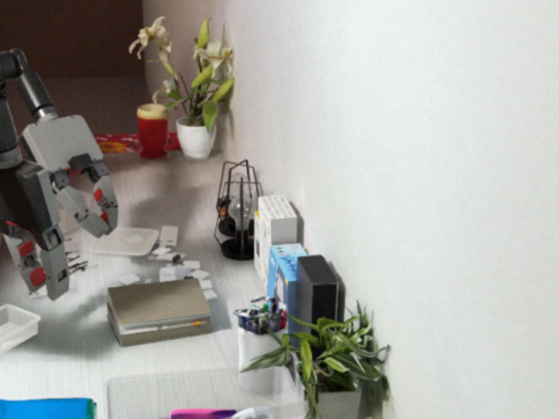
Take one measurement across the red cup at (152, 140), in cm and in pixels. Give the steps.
Real size: about 17.2 cm
Edge pixels: (152, 103), (152, 161)
Apparent size = 161 - 103 = 58 px
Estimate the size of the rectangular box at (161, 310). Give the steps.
Real size: about 20.6 cm
Edge pixels: (107, 318), (208, 305)
Apparent size = sqrt((208 - 107)^2 + (318 - 305)^2) = 102 px
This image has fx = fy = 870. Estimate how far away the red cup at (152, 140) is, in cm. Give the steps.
Depth = focal length * real size / apparent size = 870 * 17.2 / 58 = 258.0 cm
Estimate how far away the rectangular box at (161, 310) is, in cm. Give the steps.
Depth = focal length * real size / apparent size = 870 * 20.6 / 102 = 175.7 cm
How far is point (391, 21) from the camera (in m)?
1.16
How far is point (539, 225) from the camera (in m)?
0.81
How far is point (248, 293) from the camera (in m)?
1.82
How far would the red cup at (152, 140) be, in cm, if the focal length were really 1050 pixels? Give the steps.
Depth = focal length * real size / apparent size = 1050 * 17.2 / 58 = 311.4 cm
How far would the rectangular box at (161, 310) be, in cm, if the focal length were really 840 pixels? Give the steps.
Depth = focal length * real size / apparent size = 840 * 20.6 / 102 = 169.6 cm
